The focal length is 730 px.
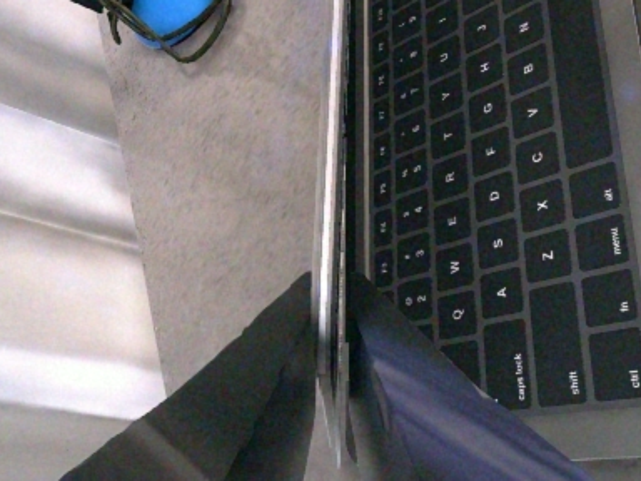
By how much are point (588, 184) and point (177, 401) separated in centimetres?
19.1

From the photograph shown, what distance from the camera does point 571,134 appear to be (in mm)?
240

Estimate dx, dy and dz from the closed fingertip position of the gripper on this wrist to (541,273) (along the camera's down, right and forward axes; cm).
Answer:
(0.0, 7.0, 12.4)

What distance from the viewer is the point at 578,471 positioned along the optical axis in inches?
2.36

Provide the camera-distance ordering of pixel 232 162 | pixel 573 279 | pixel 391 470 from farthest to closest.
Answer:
1. pixel 232 162
2. pixel 573 279
3. pixel 391 470

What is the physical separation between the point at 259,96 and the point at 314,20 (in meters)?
0.051

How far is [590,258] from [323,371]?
161 millimetres

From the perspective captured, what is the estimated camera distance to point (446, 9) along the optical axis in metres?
0.298

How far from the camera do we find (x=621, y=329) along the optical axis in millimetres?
211

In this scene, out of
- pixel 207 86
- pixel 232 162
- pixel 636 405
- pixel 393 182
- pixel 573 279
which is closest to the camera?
pixel 636 405

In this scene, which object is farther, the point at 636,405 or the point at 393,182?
the point at 393,182

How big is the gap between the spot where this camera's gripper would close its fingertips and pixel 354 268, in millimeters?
188

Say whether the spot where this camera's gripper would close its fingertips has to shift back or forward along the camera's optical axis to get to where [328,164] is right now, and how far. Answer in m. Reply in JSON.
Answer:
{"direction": "back", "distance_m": 0.024}

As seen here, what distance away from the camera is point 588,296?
22.1cm

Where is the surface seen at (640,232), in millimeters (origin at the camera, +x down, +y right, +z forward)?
(-2, 95, 214)

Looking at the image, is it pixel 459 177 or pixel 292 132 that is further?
pixel 292 132

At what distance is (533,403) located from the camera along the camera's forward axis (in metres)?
0.226

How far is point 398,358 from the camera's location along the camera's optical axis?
0.080 metres

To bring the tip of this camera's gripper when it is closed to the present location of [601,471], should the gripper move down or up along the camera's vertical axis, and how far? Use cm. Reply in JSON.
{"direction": "down", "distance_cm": 5.9}

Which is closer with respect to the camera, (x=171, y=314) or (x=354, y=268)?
(x=354, y=268)

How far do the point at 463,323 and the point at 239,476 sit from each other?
0.651 ft

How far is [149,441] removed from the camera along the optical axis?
0.065m

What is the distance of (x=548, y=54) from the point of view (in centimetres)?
25.5

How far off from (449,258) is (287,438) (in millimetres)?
189

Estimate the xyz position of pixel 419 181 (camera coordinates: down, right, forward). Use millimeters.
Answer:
(-23, 39, 284)

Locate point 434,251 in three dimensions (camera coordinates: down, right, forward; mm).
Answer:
(4, 43, 270)

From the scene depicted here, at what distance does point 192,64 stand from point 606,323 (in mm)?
334
